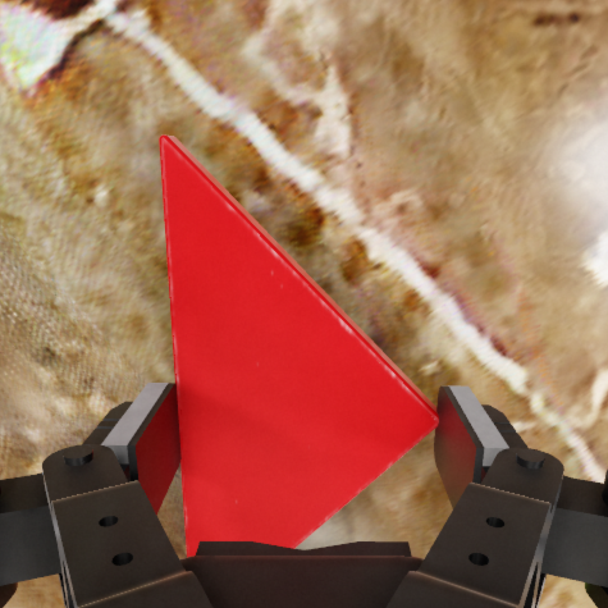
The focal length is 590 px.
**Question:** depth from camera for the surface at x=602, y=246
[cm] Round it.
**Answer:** 16 centimetres.

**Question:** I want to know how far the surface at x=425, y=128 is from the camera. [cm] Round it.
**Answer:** 16 centimetres.

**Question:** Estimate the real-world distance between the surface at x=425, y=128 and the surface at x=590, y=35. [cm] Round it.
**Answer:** 5 centimetres.

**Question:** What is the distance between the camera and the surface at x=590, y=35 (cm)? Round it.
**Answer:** 15 centimetres.

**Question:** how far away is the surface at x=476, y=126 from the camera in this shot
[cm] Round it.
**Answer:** 16 centimetres.

